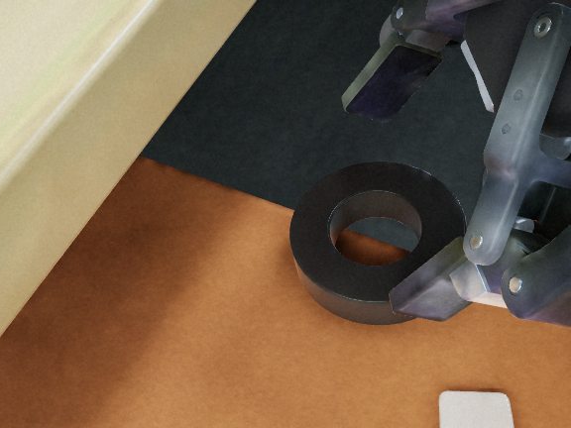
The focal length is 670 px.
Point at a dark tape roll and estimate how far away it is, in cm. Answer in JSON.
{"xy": [326, 205], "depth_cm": 26.7}
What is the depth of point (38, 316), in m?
0.298
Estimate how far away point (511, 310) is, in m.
0.166
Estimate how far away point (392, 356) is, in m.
0.244
